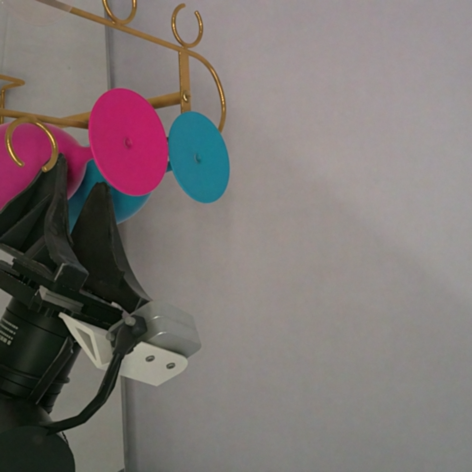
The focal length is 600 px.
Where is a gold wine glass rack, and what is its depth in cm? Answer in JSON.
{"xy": [185, 100], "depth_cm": 48.5}
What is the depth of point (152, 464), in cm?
93.2
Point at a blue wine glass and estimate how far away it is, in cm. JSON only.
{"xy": [205, 185], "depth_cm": 48.7}
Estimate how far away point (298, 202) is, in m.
0.752
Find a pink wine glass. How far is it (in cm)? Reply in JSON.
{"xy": [139, 140], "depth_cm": 43.1}
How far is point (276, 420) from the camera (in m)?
0.794
